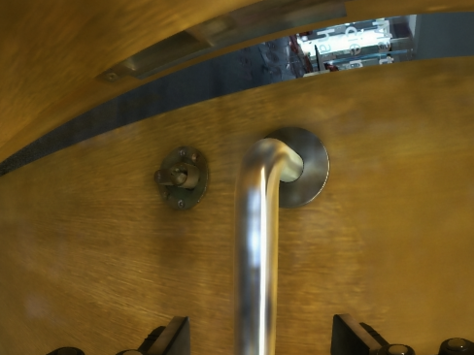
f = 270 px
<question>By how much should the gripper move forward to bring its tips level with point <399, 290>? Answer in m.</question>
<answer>Point <399, 290>: 0.016 meters.</answer>
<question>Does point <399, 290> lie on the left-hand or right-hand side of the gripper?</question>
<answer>Looks like right.</answer>
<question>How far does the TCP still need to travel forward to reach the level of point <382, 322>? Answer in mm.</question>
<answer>Point <382, 322> is 19 millimeters ahead.</answer>
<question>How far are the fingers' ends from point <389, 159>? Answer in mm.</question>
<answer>About 113 millimeters straight-line.</answer>
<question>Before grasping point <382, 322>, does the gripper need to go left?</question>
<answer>No</answer>
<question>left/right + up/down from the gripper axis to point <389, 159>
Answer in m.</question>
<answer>Move the gripper 0.074 meters to the right and 0.083 meters up.</answer>
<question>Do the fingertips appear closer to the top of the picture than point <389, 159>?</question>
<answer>No.</answer>
